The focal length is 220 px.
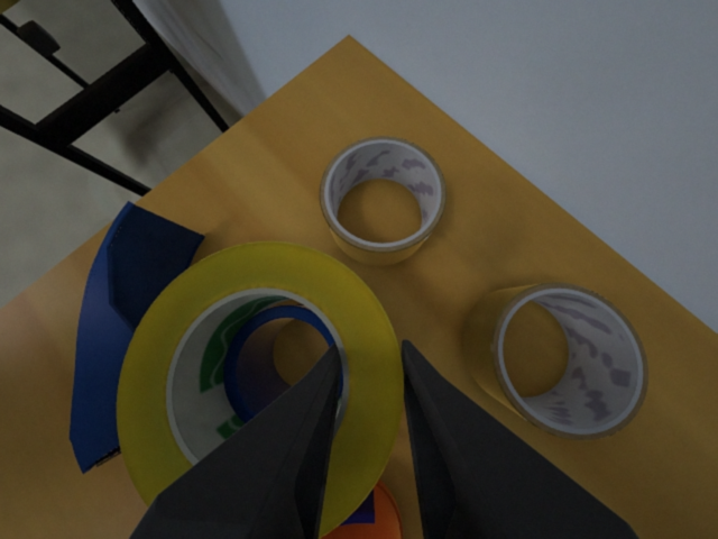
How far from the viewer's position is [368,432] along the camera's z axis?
0.299ft

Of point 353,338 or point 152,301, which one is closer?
point 353,338

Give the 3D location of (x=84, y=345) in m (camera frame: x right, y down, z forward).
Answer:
(-0.156, 0.043, 0.124)

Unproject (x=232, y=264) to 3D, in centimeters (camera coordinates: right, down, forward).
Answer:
(-6.2, -0.2, 10.7)

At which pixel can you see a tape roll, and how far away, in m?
(574, 404), 0.145 m

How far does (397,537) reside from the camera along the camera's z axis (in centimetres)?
13.5

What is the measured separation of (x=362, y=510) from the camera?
0.371 feet

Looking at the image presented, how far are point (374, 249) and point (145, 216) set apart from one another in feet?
0.523

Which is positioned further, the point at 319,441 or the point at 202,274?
the point at 202,274

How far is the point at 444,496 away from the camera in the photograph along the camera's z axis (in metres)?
0.069

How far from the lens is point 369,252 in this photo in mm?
148

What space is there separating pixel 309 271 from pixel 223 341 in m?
0.075

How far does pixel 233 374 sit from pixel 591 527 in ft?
0.484

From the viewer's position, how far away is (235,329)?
136mm

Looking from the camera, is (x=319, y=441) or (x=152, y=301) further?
(x=152, y=301)

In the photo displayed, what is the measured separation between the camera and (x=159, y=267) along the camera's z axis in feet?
0.566

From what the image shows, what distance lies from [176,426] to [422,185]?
0.207 meters

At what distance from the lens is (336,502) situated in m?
0.087
